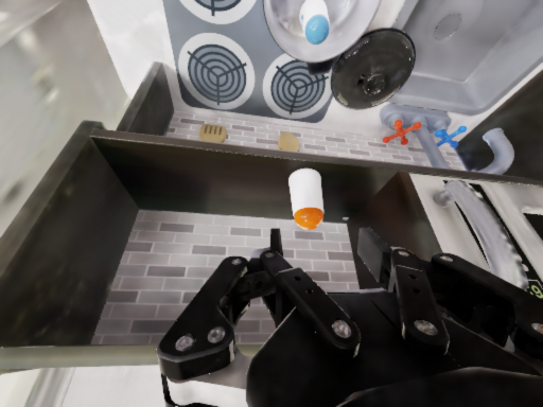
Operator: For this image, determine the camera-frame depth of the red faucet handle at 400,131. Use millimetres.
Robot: 371 millimetres
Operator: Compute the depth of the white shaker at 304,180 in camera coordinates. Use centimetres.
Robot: 21.4 centimetres
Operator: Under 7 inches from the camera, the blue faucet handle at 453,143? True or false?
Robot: False
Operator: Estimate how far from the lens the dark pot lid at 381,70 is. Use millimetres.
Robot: 321 millimetres
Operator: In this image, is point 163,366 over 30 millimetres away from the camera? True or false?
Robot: True
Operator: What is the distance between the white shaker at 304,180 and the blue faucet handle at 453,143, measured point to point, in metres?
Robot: 0.354 metres
